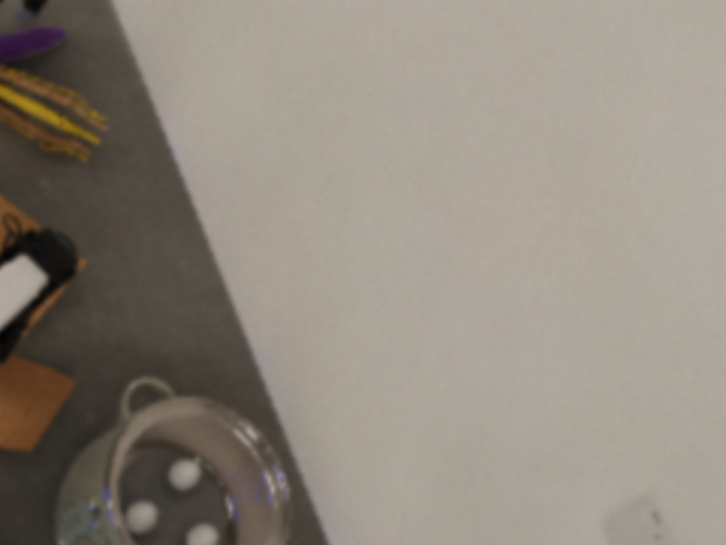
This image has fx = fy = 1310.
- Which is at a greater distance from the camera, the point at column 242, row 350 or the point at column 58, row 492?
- The point at column 242, row 350.
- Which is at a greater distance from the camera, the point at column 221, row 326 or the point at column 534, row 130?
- The point at column 221, row 326.
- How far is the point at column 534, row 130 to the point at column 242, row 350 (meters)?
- 0.59 meters.
